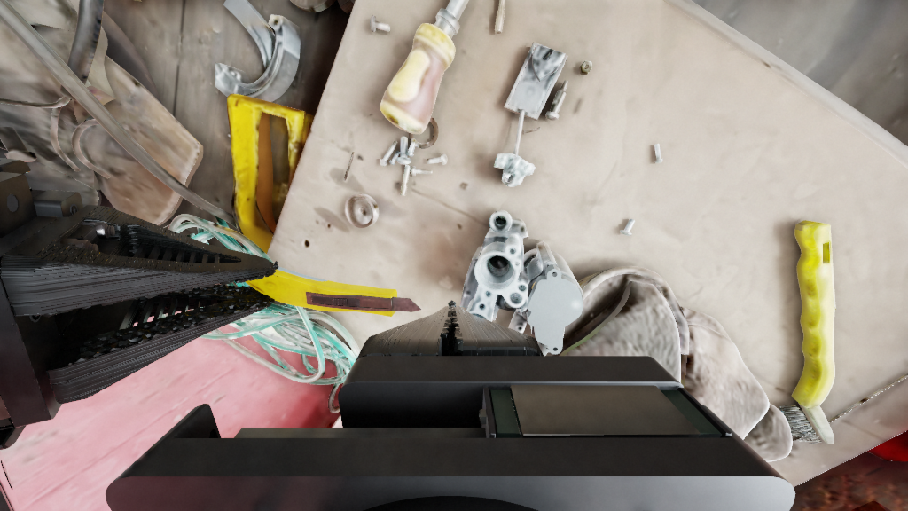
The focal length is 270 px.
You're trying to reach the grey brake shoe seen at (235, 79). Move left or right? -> Left.
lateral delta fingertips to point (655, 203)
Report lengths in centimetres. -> Right: 13.5 centimetres.
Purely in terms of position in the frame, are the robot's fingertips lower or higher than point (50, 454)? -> Higher.
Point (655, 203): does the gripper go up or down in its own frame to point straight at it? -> Up.
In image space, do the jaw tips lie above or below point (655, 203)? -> Below.
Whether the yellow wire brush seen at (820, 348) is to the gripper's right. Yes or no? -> Yes.
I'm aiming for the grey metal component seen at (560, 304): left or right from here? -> Right.
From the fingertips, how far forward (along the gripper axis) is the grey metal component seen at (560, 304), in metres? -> 0.011 metres.
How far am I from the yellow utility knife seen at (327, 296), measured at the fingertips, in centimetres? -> 7.3 centimetres.
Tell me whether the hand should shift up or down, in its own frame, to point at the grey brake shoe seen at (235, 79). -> Up.
